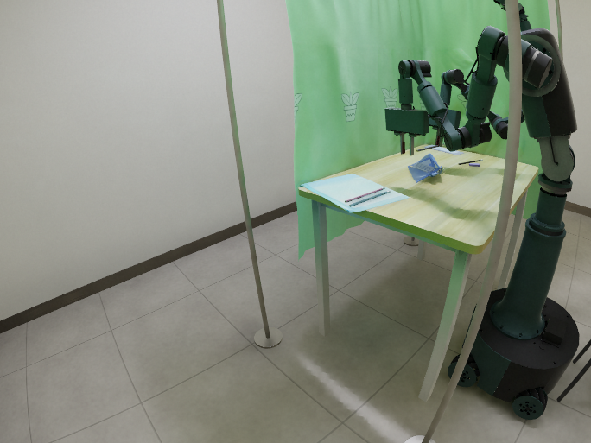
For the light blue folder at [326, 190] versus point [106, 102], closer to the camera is the light blue folder at [326, 190].
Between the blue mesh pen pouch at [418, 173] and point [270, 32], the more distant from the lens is point [270, 32].
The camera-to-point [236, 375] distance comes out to 1.28 metres.
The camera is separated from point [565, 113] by 0.62 metres.
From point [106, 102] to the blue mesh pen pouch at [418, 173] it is 1.78 metres.
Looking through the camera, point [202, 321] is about 1.62 metres away.
